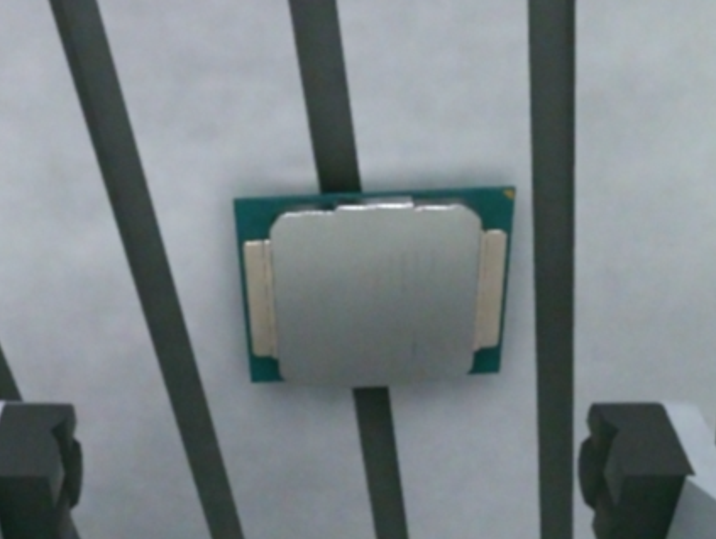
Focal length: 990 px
**Question:** Compute the depth of the cpu at pixel (381, 304) in camera coordinates. Measure in cm. Roughly is fine. Use a full sentence.
**Answer:** In camera coordinates, the cpu at pixel (381, 304) has a depth of 20 cm.

**Question:** What's the camera's distance to point (446, 202) in cm? Roughly is fine. Use a full sentence.
**Answer:** Seen from the camera, point (446, 202) lies at a depth of 19 cm.

**Question:** What is the Euclidean distance between the cpu at pixel (381, 304) and point (689, 124) in cm? Roughly is fine. Use a full sentence.
**Answer:** The distance separating the cpu at pixel (381, 304) and point (689, 124) is roughly 7 cm.

**Question:** Is it point (175, 412) or point (659, 516) that's farther from the camera? Use a full sentence.
**Answer:** Of point (175, 412) and point (659, 516), the one farther from the camera is point (175, 412).

**Question:** Can you estimate how far point (175, 412) is from point (659, 516) in cm? Roughly is fine. Use a full sentence.
**Answer:** Point (175, 412) lies at a distance from point (659, 516) of about 12 cm.

